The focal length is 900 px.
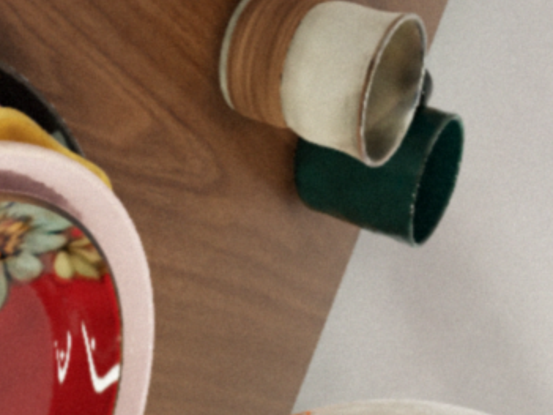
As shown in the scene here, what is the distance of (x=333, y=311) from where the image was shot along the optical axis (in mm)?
794

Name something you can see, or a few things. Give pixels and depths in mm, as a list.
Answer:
- cup [303,59]: 437 mm

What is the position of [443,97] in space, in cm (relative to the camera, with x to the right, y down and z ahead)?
(15.0, -9.9, 80.7)

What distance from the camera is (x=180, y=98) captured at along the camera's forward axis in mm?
444

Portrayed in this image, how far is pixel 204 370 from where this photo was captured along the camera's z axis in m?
0.552

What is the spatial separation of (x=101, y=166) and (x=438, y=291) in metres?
0.428

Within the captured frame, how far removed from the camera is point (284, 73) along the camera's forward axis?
445 mm

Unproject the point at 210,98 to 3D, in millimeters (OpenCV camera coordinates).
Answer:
(-32, -54, 468)

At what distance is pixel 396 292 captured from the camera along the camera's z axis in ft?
2.552

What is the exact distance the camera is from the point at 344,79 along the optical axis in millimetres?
428

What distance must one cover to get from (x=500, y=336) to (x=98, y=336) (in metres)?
0.484

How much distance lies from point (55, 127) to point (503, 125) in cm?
53.1

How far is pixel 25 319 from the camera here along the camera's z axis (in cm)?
30.2

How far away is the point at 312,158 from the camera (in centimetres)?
55.8
